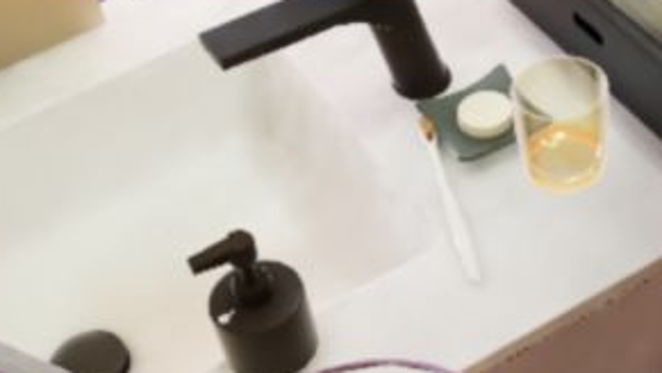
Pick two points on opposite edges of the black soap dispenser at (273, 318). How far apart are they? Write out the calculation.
Real size ≈ 6.6 cm
Opposite edges: (218, 337), (311, 306)
Size in the image = √((311 - 218)² + (337 - 306)²) = 98 px
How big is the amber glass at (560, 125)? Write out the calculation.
Real size ≈ 10.1 cm
Opposite edges: (560, 57), (560, 190)
Size in the image = 190 - 57 = 133 px
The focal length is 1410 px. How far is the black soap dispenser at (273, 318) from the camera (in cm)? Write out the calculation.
Depth = focal length × real size / size in the image = 1410 × 6.6 / 98 = 95.0 cm
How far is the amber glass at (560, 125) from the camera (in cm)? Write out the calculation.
Depth = focal length × real size / size in the image = 1410 × 10.1 / 133 = 107.1 cm
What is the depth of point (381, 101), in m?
1.178
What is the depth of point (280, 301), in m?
0.962
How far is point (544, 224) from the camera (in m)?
1.062
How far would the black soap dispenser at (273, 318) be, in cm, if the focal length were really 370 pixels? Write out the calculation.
Depth = focal length × real size / size in the image = 370 × 6.6 / 98 = 24.9 cm
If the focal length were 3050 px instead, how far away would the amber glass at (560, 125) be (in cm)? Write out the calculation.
Depth = focal length × real size / size in the image = 3050 × 10.1 / 133 = 231.6 cm
